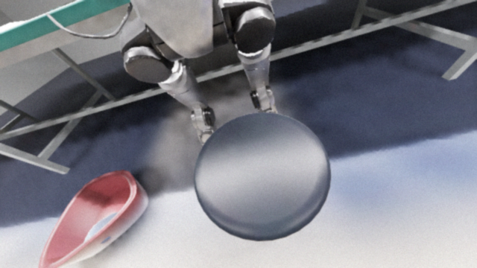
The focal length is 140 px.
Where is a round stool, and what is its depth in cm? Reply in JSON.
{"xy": [261, 181], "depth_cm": 31.7}
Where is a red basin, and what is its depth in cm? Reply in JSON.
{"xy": [102, 206], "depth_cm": 85.3}
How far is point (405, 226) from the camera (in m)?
0.510
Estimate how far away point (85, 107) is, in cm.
136.3
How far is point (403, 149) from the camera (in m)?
0.663
